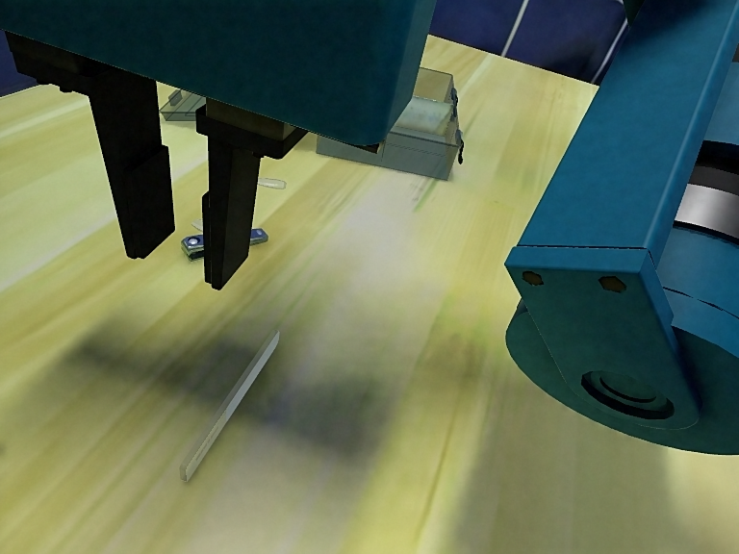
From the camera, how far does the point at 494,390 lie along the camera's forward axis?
0.288m

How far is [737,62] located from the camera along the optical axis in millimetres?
149

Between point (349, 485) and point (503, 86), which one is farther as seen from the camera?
point (503, 86)

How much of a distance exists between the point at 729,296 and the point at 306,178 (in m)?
0.347

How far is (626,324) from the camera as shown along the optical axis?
117mm

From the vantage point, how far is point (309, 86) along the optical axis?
0.123 m

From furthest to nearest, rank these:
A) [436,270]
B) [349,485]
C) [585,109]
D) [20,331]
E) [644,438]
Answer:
[585,109], [436,270], [20,331], [349,485], [644,438]

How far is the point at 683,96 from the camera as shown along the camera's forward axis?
0.423 ft

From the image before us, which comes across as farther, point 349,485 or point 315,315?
point 315,315

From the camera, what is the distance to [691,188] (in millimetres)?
132

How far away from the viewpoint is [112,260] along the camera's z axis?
0.308 meters

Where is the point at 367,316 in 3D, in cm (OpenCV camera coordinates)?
(-0.1, 2.5, 31.3)

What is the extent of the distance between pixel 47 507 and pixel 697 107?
256mm

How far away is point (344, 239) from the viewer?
36.9cm

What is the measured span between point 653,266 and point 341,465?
174mm

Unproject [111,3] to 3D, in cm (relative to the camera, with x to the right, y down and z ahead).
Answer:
(-6.4, -6.8, 12.6)

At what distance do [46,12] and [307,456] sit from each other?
0.193 metres

